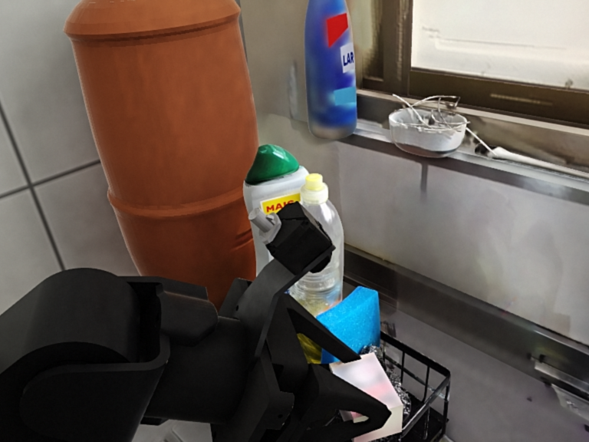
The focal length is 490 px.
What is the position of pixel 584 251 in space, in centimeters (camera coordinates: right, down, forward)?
(29.8, 3.1, 50.3)

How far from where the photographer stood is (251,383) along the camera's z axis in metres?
0.25

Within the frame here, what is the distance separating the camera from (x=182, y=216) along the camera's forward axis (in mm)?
527

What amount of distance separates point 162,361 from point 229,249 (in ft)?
1.14

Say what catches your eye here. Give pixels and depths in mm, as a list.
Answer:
- white brush (480, 146): 565 mm
- blue cleaner bottle (337, 67): 602 mm
- white dish (447, 130): 545 mm
- black wire caddy (422, 423): 537 mm

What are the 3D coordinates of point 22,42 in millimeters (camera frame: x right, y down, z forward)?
(-296, -194, 541)

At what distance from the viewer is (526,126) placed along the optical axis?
0.53 m

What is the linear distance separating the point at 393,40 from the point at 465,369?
0.43 m

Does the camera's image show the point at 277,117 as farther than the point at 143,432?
Yes

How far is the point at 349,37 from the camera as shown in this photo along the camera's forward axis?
59.7cm

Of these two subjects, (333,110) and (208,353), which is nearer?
(208,353)

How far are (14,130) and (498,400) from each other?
0.63 meters

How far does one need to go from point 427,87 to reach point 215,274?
0.36 meters

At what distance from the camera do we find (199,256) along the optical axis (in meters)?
0.56

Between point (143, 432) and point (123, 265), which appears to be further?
point (123, 265)

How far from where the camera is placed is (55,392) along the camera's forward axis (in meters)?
0.21

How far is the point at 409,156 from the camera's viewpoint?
61.5 centimetres

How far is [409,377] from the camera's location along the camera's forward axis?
59.8 centimetres
